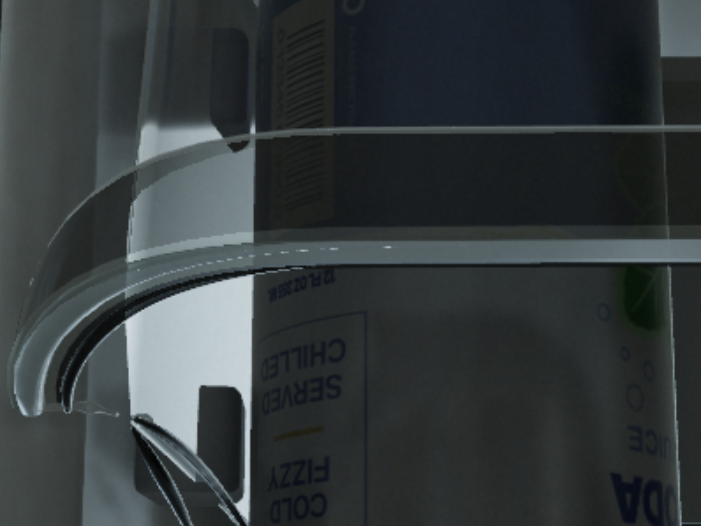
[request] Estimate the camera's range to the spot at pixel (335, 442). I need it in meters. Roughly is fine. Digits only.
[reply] 0.23
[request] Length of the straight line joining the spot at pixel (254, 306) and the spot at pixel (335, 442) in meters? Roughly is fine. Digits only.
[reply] 0.03
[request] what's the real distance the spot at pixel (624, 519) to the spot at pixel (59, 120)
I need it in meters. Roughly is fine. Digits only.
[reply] 0.10
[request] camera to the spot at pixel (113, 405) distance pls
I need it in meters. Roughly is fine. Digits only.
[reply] 0.24
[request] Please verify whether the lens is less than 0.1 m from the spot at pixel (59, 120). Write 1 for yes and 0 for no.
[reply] 0
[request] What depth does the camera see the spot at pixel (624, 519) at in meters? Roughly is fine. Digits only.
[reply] 0.22
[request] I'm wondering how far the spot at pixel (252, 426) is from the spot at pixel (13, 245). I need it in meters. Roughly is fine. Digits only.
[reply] 0.05
